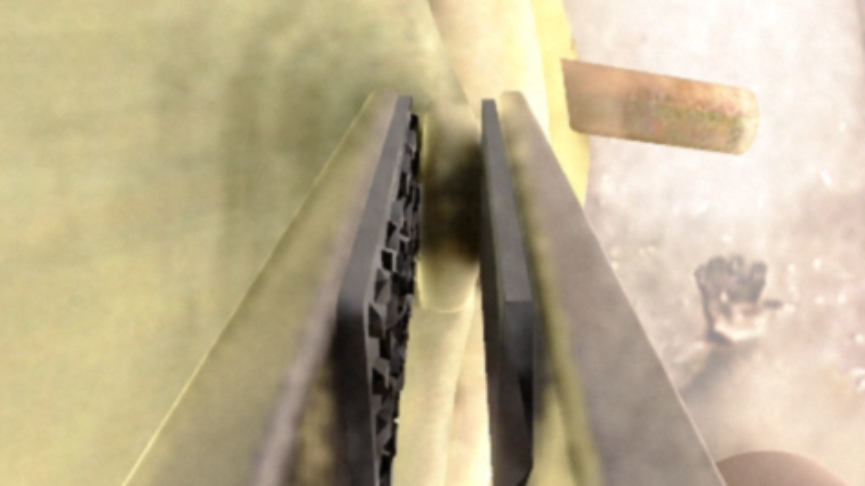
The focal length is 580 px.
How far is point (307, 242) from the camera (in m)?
0.047
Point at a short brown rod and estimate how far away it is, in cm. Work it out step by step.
Position in the image: (730, 110)
Edges: (651, 142), (662, 75)
Apparent size = √((662 - 651)² + (142 - 75)²) = 68 px
Real size ≈ 2.2 cm
Depth = focal length · real size / apparent size = 580 · 2.2 / 68 = 18.8 cm
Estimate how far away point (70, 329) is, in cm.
8.2
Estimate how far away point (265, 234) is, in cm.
9.4
